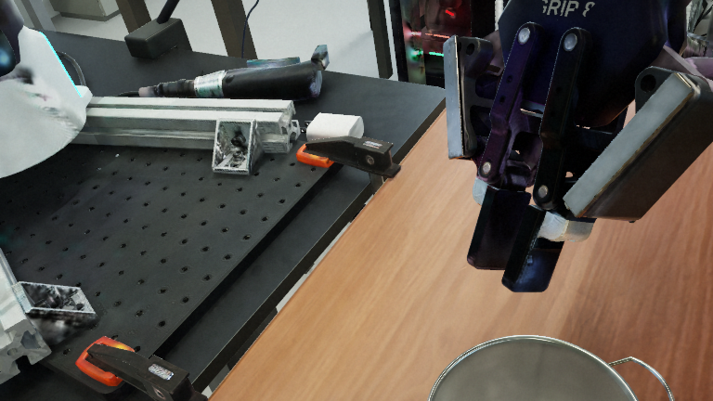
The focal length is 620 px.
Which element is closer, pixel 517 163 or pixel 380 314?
pixel 517 163

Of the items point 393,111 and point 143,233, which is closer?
point 143,233

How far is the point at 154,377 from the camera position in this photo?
384 mm

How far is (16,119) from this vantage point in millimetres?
564

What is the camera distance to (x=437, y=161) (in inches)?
21.84

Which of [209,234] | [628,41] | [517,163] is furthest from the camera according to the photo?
[209,234]

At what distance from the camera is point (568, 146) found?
0.774 feet

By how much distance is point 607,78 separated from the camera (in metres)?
0.225

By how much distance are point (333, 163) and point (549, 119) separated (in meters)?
0.365

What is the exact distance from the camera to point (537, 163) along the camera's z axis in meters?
0.276

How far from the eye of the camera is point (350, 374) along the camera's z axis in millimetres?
393

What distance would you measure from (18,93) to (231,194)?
0.695ft

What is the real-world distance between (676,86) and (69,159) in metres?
0.641

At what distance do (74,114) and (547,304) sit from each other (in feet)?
1.592

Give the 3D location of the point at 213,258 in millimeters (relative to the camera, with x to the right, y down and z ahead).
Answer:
(-118, 48, 511)

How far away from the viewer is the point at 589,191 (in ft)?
0.718

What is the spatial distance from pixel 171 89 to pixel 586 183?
619 mm

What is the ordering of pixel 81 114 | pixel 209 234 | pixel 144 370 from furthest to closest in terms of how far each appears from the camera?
1. pixel 81 114
2. pixel 209 234
3. pixel 144 370

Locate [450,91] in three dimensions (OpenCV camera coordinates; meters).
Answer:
(0.044, -0.051, 0.292)

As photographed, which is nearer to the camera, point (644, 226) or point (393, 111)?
point (644, 226)

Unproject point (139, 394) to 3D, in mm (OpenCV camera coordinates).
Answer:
(-151, 135, 432)

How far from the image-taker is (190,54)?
885 mm

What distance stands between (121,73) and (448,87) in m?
0.701
